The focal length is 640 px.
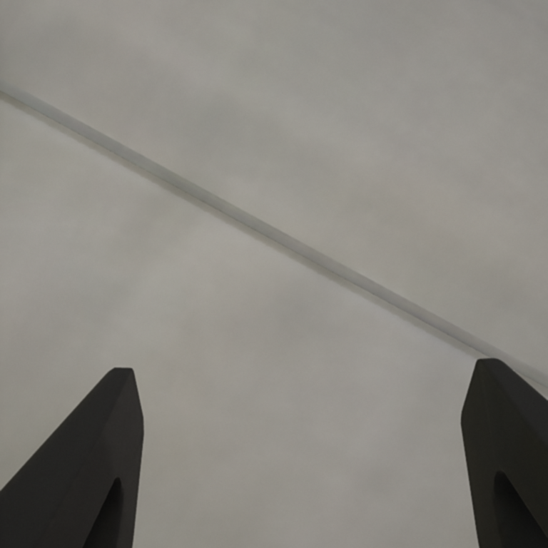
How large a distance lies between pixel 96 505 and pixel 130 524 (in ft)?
0.06

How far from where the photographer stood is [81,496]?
6.9 centimetres

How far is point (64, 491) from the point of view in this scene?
0.06 m

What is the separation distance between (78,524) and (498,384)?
0.173 ft

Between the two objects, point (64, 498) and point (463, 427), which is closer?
point (64, 498)

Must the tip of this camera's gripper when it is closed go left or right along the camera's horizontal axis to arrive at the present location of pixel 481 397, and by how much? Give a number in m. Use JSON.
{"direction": "right", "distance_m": 0.025}

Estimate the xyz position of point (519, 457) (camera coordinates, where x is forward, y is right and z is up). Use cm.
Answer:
(7.4, 2.9, -2.1)

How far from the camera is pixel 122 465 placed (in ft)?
0.28

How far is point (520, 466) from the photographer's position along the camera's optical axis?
0.07m

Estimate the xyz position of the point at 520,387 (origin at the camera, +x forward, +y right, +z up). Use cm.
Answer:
(8.0, 3.1, -1.4)

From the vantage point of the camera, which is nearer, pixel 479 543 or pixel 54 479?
pixel 54 479

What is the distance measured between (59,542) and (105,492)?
0.049 ft

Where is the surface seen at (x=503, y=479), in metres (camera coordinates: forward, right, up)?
(0.083, 0.030, -0.027)

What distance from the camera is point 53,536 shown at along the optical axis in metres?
0.06

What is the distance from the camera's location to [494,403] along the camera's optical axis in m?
0.08

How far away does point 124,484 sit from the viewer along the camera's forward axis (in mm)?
86

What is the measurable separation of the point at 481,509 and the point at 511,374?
0.065 feet

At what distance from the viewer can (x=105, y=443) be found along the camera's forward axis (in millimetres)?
77

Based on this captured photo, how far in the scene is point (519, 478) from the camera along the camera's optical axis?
2.93 inches

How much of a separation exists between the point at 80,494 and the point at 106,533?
0.02m

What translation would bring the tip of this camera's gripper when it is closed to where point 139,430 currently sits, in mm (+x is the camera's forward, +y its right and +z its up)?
(1, -24, -6)

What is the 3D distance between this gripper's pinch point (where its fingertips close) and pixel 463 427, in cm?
2.5

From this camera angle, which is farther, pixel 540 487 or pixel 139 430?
pixel 139 430
